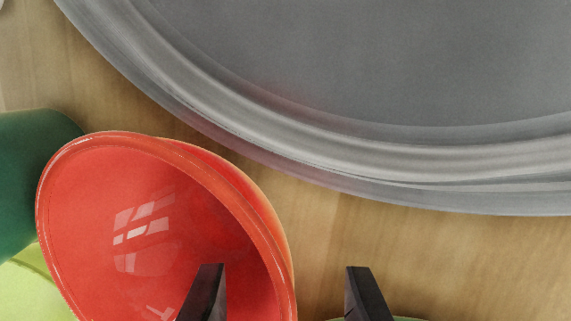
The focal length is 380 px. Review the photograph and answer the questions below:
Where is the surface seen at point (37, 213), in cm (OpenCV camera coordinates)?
(-9.6, 2.0, 14.6)

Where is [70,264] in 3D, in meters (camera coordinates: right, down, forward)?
(-0.091, 0.044, 0.162)

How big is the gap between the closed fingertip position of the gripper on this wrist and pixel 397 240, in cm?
5.7

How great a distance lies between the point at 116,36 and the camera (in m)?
0.155

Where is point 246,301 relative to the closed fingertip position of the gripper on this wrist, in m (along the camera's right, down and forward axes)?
(-0.018, 0.023, 0.052)

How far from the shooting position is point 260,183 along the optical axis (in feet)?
0.549

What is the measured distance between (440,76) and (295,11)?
2.12 inches

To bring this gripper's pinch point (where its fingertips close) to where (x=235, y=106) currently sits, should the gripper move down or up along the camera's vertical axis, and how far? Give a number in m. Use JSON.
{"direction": "up", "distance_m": 0.062}

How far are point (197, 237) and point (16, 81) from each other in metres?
0.130

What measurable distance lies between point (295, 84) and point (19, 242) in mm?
136

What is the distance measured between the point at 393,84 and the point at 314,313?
114 millimetres

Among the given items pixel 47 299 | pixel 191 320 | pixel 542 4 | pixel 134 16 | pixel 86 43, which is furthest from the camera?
pixel 47 299

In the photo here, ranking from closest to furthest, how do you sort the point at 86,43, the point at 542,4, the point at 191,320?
the point at 191,320 < the point at 542,4 < the point at 86,43

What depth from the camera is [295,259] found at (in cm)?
17.5

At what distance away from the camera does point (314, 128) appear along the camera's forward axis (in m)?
0.145

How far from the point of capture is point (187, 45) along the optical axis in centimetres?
15.4

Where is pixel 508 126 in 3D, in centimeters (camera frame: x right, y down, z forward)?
(7.1, -1.1, 12.1)

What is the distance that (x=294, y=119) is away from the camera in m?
0.148

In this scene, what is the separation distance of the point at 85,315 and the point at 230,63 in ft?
0.402

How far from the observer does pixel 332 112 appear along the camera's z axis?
0.463 feet

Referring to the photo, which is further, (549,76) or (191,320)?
(549,76)

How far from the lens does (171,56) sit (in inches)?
6.12

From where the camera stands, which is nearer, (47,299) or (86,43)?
(86,43)

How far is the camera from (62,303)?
0.834ft

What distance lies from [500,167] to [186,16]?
12.6cm

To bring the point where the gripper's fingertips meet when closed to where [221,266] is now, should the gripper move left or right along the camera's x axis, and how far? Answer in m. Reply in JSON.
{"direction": "left", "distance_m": 0.019}
